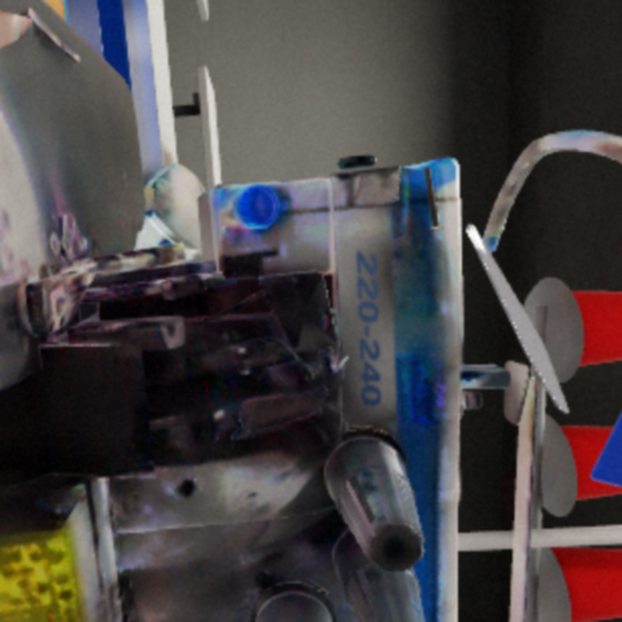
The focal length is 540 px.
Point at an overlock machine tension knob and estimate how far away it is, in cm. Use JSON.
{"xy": [396, 541], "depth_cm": 13.6}
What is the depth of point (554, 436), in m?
0.486
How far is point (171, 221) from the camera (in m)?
0.573
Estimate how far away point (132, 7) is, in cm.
61.9
